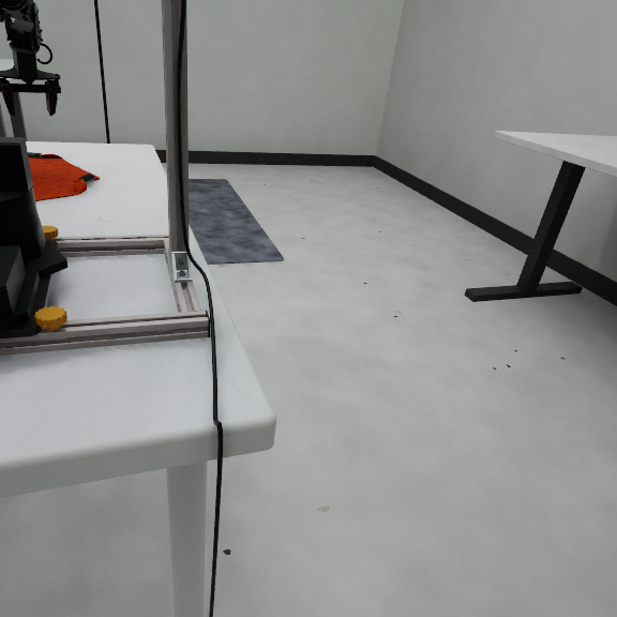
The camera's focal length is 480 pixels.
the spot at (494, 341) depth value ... 79.0 inches
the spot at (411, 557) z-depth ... 43.3 inches
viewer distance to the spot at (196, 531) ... 19.0 inches
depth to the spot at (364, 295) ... 88.0 inches
